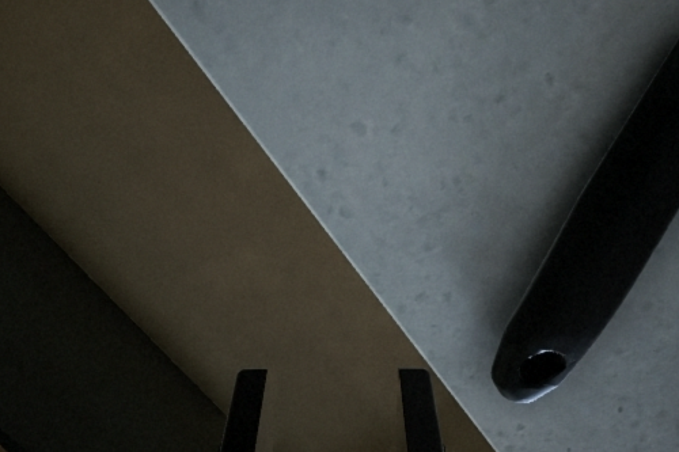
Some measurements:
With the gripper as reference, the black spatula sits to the right.
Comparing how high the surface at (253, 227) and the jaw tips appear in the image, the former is higher.
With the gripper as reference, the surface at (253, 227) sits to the left.
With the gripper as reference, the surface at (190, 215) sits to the left.
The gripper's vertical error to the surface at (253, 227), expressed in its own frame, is 100 mm down.
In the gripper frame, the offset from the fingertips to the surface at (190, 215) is 96 mm left, 92 mm down and 280 mm forward.
